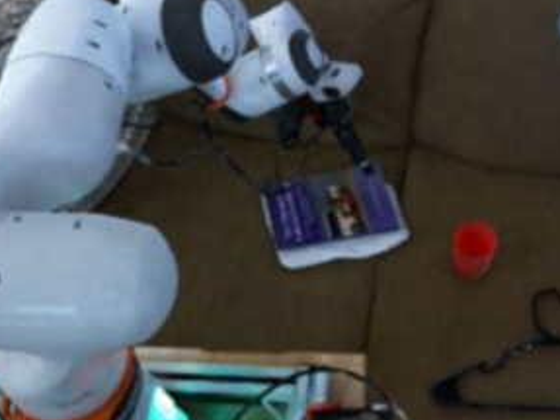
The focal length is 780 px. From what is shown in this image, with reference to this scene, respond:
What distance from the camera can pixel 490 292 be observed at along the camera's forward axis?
1.350 meters

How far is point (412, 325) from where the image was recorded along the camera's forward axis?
1.320 meters

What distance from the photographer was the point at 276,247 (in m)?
1.407

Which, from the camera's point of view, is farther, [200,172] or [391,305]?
[200,172]

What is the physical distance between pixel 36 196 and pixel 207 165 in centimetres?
83.6

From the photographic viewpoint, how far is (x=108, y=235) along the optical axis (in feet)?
2.104

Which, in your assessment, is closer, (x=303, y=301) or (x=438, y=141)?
(x=303, y=301)

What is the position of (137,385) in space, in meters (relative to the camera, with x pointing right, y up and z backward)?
(-0.142, -0.179, -0.852)

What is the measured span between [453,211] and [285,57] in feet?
1.542

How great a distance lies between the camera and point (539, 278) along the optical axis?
4.465ft

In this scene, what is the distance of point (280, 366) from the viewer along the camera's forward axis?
1.035 m

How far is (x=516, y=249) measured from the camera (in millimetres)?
1399

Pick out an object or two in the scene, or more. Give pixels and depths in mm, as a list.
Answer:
- red cup (473, 251): 1392 mm
- book (324, 206): 1465 mm
- black clothes hanger (440, 391): 1242 mm

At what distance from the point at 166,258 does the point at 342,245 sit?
0.777 meters

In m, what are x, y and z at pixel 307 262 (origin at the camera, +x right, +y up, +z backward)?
(0.050, -0.092, -1.390)

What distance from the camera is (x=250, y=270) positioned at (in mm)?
1403

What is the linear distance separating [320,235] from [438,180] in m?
0.271
